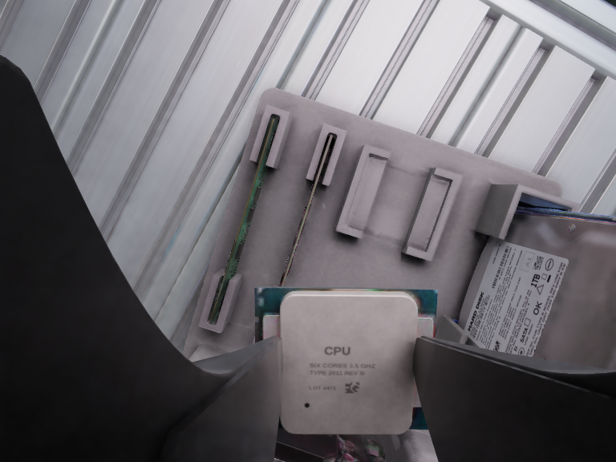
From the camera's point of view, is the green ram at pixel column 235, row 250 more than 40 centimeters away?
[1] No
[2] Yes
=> 1
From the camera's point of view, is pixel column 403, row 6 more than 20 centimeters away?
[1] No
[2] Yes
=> 2
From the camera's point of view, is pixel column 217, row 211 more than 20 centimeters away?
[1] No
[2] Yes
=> 2
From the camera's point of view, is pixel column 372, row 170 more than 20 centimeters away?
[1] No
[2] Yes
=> 2
